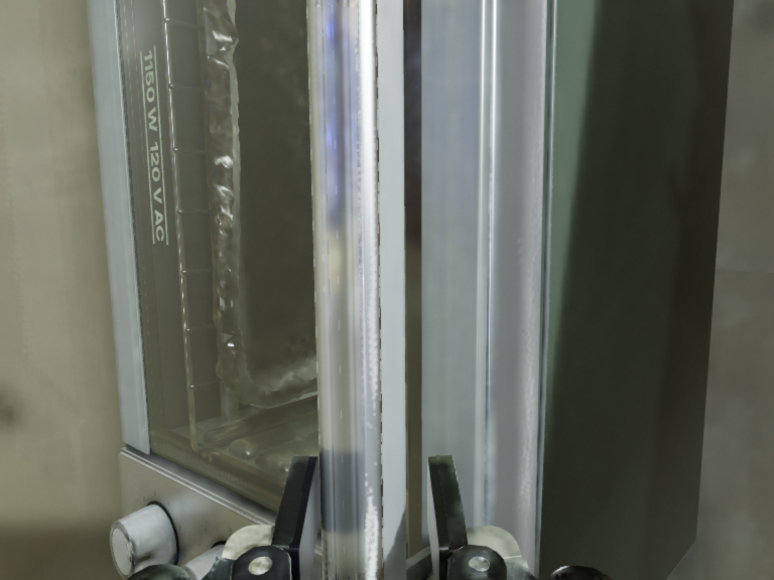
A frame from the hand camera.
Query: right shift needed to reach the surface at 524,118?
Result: Yes
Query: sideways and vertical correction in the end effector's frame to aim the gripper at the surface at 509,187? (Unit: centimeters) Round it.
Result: 4 centimeters to the right, 8 centimeters up
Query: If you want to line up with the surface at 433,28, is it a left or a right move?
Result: Right
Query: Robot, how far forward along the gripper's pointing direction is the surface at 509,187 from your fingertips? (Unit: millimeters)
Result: 43 millimeters
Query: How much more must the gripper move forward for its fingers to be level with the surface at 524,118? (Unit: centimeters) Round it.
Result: 5 centimeters
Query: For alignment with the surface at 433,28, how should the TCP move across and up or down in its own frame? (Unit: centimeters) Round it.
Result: 2 centimeters to the right, 13 centimeters up
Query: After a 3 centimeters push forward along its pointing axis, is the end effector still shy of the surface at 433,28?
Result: Yes
